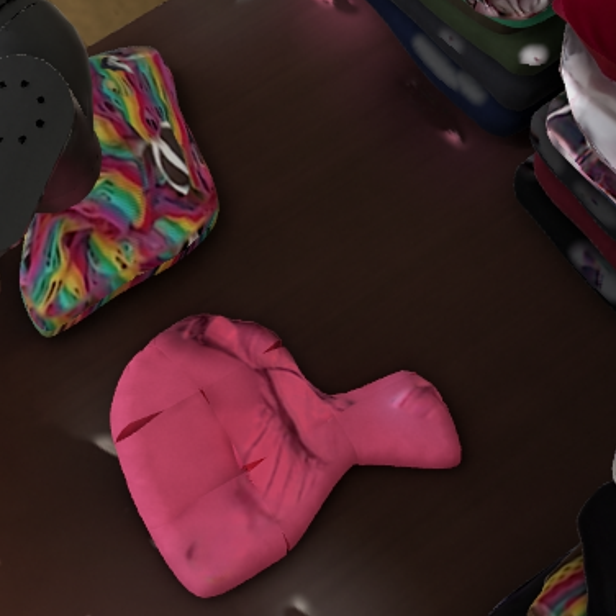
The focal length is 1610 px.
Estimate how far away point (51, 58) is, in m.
1.051
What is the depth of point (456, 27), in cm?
149.5
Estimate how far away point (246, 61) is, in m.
1.618
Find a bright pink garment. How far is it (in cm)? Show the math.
Pixel: (197, 477)
Edges: (212, 314), (319, 508)
Size in the image = √((319 - 212)² + (508 - 314)²) = 222 px
Real size ≈ 19.7 cm
Distance = focal length · real size / size in the image = 1610 · 19.7 / 222 = 142.9 cm
